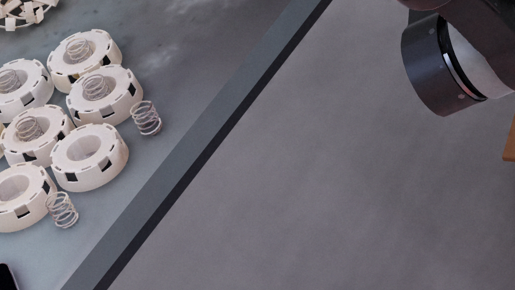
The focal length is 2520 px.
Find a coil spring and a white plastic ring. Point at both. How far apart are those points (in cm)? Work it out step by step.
Coil spring: pixel (48, 207), depth ≈ 207.8 cm
White plastic ring: pixel (84, 148), depth ≈ 215.1 cm
Gap in the image plane ≈ 5.3 cm
Depth gap = 215.1 - 207.8 = 7.3 cm
Total distance = sqrt(gap in the image plane^2 + depth gap^2) = sqrt(5.3^2 + 7.3^2) = 9.0 cm
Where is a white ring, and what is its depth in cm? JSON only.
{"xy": [10, 195], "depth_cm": 214.7}
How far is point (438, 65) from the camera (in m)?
1.834
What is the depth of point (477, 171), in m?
3.000
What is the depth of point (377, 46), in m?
3.269
